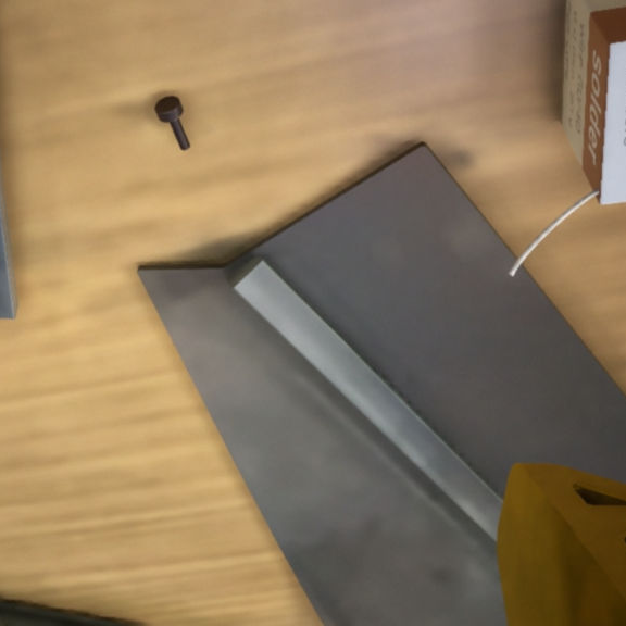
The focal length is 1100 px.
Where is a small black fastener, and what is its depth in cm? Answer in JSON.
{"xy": [164, 109], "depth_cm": 24.0}
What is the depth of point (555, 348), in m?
0.282
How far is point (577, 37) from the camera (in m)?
0.219
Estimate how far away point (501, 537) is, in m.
0.130
